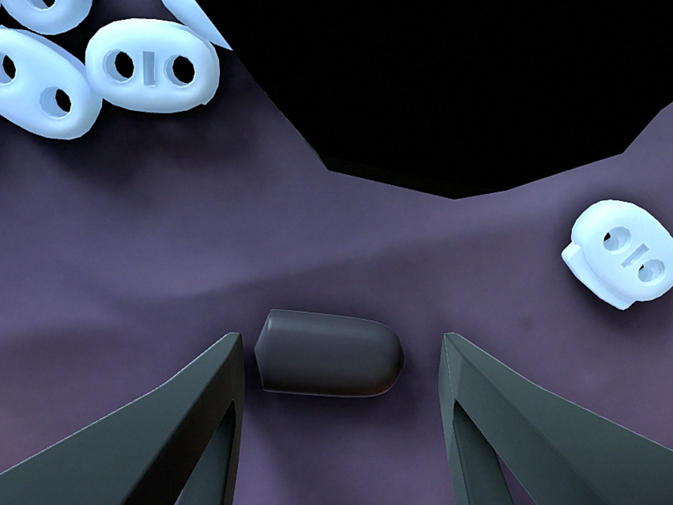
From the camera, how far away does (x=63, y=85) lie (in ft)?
0.34

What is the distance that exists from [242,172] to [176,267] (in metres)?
0.02

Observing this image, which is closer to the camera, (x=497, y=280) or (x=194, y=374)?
(x=194, y=374)

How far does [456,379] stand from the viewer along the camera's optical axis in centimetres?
11.5

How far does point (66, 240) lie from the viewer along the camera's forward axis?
4.77 inches

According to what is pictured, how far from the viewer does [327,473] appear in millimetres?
143

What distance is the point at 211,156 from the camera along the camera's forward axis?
11.7 centimetres

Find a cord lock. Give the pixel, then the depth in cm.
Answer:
[591, 257], 11.9 cm

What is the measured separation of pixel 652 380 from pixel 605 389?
0.01 m

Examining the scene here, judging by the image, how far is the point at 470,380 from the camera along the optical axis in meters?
0.11

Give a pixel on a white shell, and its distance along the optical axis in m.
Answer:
(160, 39), 0.102 m

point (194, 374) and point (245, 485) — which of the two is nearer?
point (194, 374)

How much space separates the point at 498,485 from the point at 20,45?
11.2cm

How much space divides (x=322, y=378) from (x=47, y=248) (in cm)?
6.0

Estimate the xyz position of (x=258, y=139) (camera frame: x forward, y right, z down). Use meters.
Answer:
(0.116, -0.015, -0.021)

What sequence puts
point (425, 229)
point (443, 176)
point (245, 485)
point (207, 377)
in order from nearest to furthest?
point (443, 176), point (207, 377), point (425, 229), point (245, 485)

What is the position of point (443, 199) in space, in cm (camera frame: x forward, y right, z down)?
(12.2, 2.1, -1.0)

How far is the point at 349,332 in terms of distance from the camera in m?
0.12

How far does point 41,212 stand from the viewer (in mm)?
119
